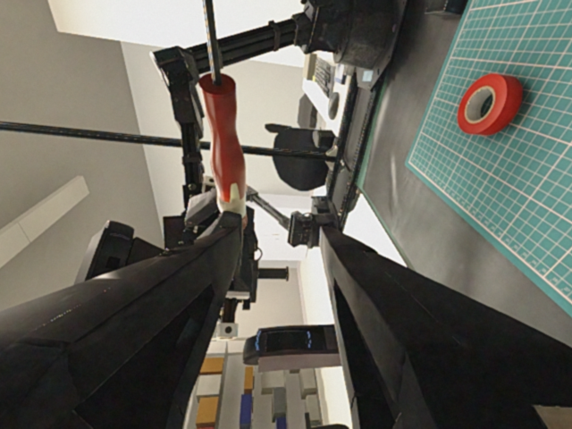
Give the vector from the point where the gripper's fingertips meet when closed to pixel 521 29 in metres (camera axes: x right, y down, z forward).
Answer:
(0.231, -0.190, 0.123)

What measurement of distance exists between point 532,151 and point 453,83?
152 mm

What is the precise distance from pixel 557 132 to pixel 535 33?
0.329 ft

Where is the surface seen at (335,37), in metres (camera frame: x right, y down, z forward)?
(0.101, -0.355, 0.497)

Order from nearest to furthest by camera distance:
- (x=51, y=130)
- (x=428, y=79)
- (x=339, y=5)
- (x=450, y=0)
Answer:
(x=450, y=0), (x=428, y=79), (x=339, y=5), (x=51, y=130)

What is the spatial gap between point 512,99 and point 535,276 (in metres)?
0.165

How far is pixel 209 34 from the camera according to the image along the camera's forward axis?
80 millimetres

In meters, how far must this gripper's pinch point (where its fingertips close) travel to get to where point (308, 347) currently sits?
0.211

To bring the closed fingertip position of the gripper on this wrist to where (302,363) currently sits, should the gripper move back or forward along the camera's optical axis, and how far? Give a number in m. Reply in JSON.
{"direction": "forward", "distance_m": 0.162}

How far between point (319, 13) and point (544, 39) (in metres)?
0.366

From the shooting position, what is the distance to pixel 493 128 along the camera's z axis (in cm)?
24.3

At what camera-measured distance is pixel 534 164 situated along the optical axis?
21.4 cm

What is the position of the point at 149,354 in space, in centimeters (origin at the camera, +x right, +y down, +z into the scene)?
(-3.5, 3.6, 6.7)

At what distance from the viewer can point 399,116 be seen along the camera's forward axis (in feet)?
1.468

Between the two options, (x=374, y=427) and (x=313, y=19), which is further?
(x=313, y=19)

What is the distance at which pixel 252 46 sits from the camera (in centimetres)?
45.1

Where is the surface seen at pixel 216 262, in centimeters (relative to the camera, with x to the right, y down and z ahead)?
(-2.3, 1.6, 8.6)

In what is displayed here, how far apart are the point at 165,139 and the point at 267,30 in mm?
415

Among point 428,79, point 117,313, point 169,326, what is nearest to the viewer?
point 117,313

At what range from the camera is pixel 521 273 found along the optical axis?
0.730ft

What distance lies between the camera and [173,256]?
0.245 ft

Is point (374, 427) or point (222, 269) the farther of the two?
point (222, 269)

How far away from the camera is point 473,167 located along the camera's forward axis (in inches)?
10.98

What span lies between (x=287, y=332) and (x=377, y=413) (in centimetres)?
23.5

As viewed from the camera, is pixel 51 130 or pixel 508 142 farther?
pixel 51 130

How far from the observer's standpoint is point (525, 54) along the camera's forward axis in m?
0.225

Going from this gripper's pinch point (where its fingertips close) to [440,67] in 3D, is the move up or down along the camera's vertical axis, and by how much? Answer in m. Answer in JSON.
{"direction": "up", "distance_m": 0.222}
